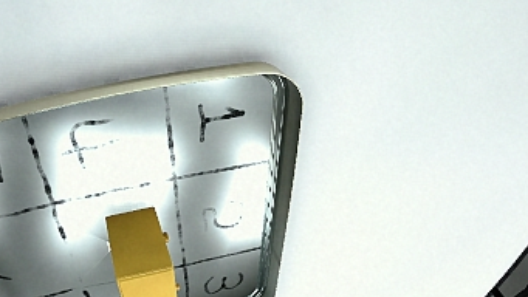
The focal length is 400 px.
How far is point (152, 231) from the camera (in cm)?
17.4
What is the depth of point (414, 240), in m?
0.303
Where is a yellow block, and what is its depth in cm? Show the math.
Location: (144, 280)
Endpoints: (114, 274), (171, 261)
Size in pixels = √((171 - 114)² + (274 - 261)²) = 58 px
Physical size ≈ 2.4 cm
Distance = focal length × physical size / size in pixels = 400 × 2.4 / 58 = 16.6 cm
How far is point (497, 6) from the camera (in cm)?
17.4
